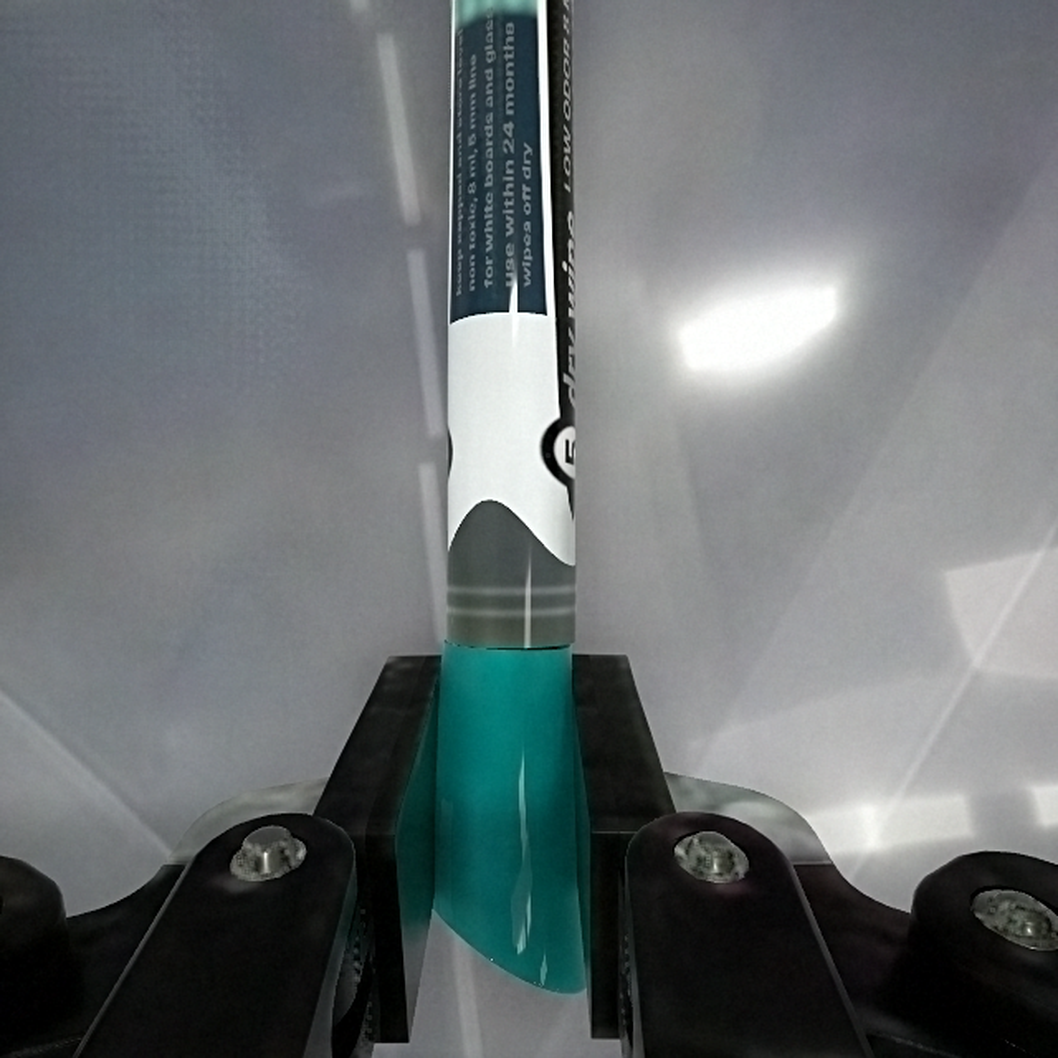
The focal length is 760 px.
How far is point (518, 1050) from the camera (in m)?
0.110
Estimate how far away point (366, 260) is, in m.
0.114
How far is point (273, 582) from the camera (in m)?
0.114
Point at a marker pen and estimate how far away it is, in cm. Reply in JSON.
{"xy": [534, 420], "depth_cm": 8.7}
